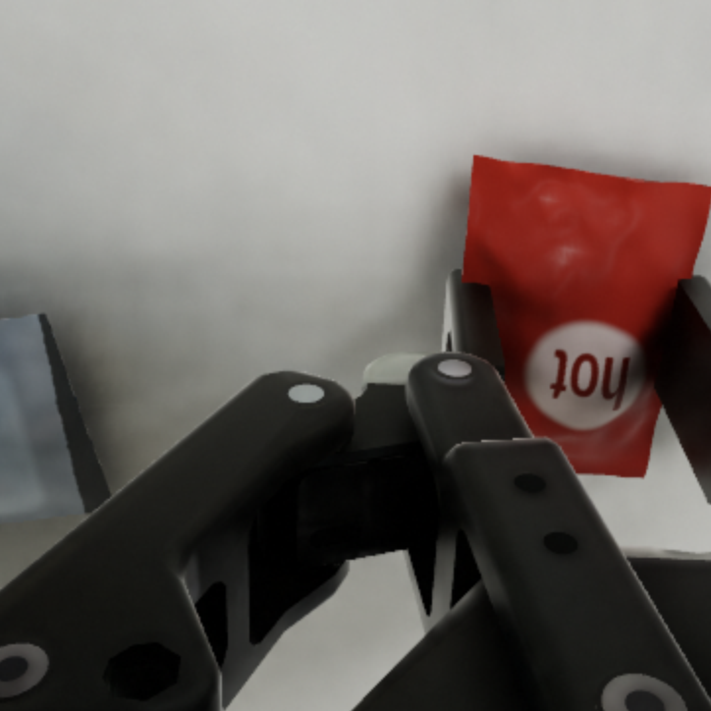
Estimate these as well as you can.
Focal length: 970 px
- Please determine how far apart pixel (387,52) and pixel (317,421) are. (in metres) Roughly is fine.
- roughly 0.06 m
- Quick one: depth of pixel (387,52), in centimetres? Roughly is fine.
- The camera is 14 cm from pixel (387,52).
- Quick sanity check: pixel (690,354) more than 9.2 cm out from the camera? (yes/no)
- yes
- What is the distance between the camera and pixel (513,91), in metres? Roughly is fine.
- Its depth is about 0.14 m.
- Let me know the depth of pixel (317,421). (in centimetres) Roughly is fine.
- Somewhere near 11 cm.
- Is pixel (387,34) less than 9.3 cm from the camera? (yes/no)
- no
